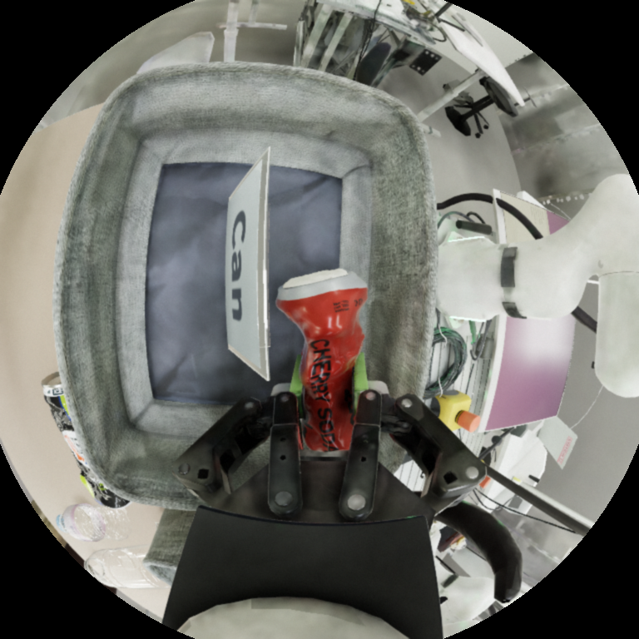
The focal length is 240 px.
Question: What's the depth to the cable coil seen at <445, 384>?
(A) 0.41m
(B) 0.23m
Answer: A

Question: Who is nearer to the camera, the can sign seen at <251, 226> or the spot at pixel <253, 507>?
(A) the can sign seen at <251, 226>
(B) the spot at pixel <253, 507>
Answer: B

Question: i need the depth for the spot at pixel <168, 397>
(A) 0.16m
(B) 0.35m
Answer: A

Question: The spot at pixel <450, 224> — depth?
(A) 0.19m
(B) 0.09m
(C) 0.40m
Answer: C

